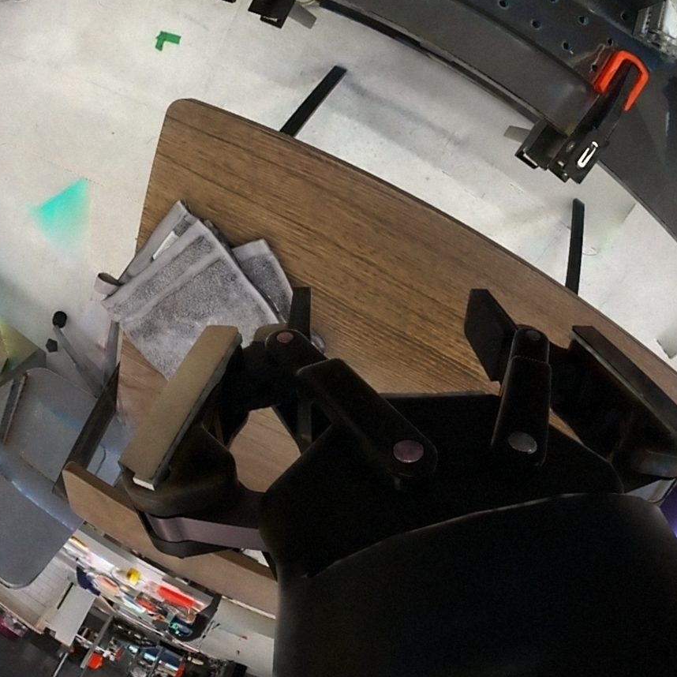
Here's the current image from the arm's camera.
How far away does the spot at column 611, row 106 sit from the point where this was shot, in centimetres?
~18.9 centimeters.
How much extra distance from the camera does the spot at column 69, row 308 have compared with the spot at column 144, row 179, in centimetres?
~34.5 centimeters.
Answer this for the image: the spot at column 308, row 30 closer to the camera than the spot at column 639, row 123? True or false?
False.
